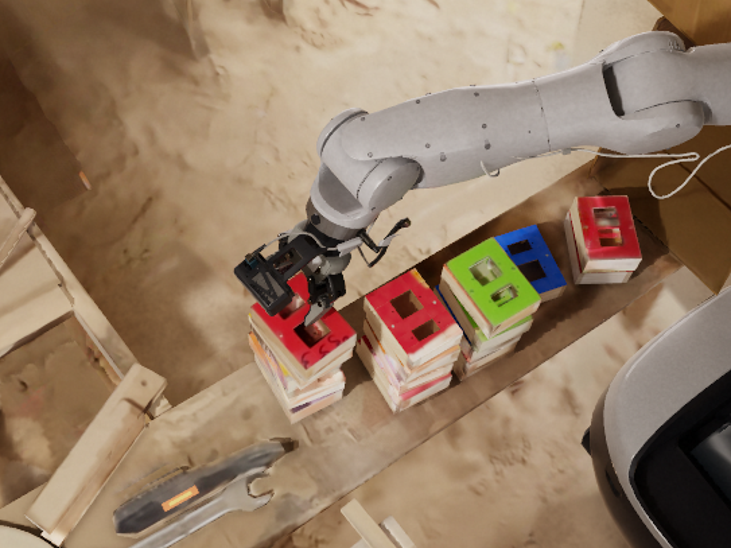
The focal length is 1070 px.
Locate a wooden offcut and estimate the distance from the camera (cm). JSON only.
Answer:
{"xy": [84, 459], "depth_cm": 144.8}

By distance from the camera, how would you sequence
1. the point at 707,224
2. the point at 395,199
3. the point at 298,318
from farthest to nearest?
the point at 707,224 > the point at 298,318 > the point at 395,199

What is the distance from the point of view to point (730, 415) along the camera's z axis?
225.1 centimetres

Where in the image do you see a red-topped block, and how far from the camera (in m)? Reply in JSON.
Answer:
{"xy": [413, 338], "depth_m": 1.381}

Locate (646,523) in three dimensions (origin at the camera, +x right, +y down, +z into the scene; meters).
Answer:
(0.527, 0.467, 2.007)

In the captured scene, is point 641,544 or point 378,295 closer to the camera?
point 378,295

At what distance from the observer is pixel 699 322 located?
212.2cm

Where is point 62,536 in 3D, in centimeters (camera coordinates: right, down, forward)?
(-39.6, 34.3, 141.0)

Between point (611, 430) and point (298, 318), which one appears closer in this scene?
point (298, 318)

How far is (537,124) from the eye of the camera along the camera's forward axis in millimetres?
1124

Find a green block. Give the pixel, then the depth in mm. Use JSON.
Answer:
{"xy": [505, 302], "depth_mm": 1453}

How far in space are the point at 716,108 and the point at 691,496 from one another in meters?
1.133

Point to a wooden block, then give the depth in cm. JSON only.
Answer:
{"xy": [434, 364], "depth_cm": 141.8}

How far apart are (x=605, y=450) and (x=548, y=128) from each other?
44.19 inches

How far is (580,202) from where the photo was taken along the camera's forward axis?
1630 millimetres

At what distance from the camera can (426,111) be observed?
1.131 m

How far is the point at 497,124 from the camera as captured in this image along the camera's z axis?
3.675 ft

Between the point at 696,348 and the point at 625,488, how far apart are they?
306mm

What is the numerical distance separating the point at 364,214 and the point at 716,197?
79.3 centimetres

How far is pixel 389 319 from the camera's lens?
1391 millimetres

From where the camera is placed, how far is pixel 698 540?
202.8cm
